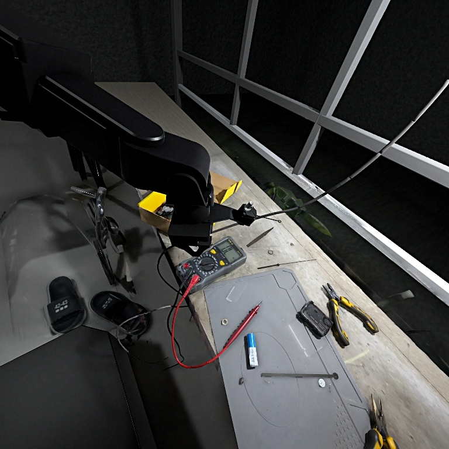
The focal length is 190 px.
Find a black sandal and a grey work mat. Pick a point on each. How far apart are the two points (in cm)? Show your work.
Black sandal: pixel (71, 313), depth ~ 81.7 cm
Grey work mat: pixel (342, 422), depth ~ 31.0 cm
Offset in the image plane ~ 84.0 cm
Depth offset = 81.7 - 31.0 = 50.7 cm
Straight-line distance = sqrt(offset in the image plane**2 + depth offset**2) = sqrt(84.0**2 + 50.7**2) = 98.1 cm
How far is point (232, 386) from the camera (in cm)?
32.1
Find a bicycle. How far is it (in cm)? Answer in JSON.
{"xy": [97, 217], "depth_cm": 75.1}
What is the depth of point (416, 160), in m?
0.38
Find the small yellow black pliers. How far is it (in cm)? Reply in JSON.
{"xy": [350, 307], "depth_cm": 42.9}
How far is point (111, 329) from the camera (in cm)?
81.7
